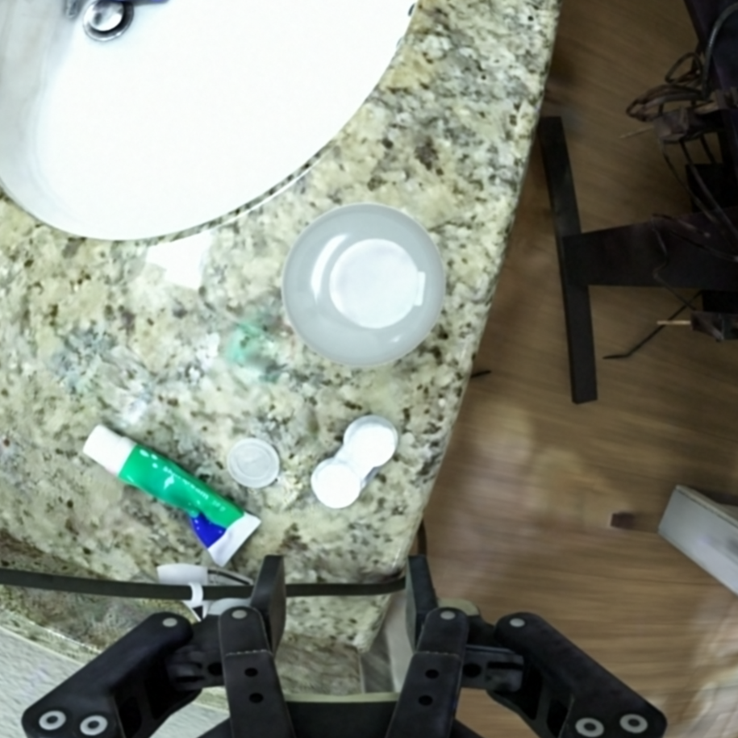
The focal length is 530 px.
Input: What's the 3D distance the green tube @ [204, 513] to the point at [264, 421] in meters? Format: JSON
Output: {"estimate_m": 0.070}
Input: What's the 3D distance the point at [615, 257] to the point at [695, 631] in meters? Format: JSON
Output: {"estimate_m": 1.357}
Input: What's the 3D distance the point at [151, 630] to the point at [369, 277] in meters? Format: JSON
Output: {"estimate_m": 0.116}
Input: What's the 3D distance the point at [58, 68] to the point at [669, 692] in meters? Format: JSON
Output: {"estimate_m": 2.246}
Input: Give the range difference of the point at [58, 68] relative to the green tube @ [204, 513]. Measure in meters. Format: JSON
Output: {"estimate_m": 0.091}
